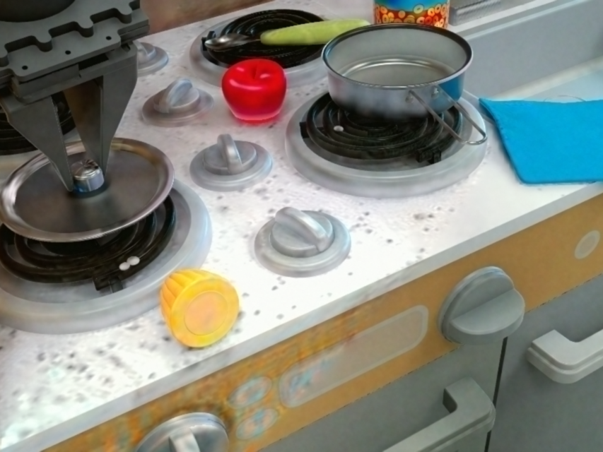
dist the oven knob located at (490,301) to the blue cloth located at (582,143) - 11.7 centimetres.
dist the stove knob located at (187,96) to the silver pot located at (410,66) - 16.5 centimetres.
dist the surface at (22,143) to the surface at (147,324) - 19.4 centimetres.
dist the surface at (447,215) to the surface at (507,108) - 12.4 centimetres.
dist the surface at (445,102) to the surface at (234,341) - 21.4 centimetres.
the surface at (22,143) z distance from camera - 47.6 centimetres.
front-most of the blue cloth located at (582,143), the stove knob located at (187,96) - The blue cloth.
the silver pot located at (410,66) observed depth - 51.8 centimetres.
